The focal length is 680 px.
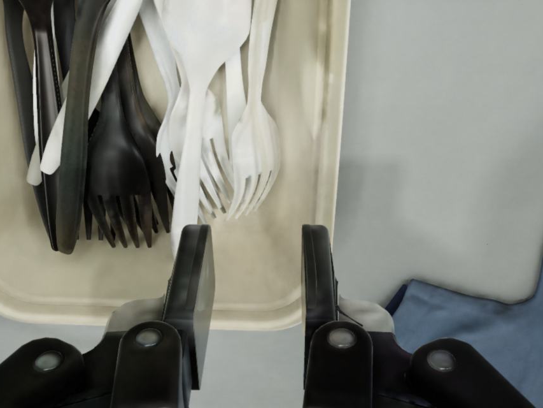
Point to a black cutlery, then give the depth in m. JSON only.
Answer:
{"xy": [34, 14], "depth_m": 0.250}

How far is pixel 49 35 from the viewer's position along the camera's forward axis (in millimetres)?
257

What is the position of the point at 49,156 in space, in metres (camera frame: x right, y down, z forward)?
(-0.090, -0.019, 0.279)

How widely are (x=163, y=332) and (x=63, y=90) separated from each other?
0.542 feet

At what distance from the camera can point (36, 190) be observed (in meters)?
0.298

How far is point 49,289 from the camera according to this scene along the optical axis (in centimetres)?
30.3

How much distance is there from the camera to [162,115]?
297 millimetres

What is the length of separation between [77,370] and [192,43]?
0.157 meters

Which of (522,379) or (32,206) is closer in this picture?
(32,206)

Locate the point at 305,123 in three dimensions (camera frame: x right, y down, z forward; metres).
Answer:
(0.013, -0.030, 0.260)

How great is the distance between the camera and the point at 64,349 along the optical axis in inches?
5.20

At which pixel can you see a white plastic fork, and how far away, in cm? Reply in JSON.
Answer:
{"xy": [250, 148], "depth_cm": 28.3}

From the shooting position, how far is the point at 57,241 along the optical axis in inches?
11.76

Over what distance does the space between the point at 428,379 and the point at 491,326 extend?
23.3 cm

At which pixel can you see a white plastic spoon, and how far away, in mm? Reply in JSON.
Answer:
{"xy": [198, 21], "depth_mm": 253}

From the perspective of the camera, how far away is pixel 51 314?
0.297m

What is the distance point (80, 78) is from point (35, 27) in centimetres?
2.5

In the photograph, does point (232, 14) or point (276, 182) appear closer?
point (232, 14)

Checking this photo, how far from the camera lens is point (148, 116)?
285 mm

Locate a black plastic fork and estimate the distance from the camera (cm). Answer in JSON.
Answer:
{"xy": [109, 180], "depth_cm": 28.3}

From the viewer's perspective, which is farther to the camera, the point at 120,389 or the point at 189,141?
the point at 189,141

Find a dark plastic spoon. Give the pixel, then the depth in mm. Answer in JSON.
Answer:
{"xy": [76, 148], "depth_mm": 271}
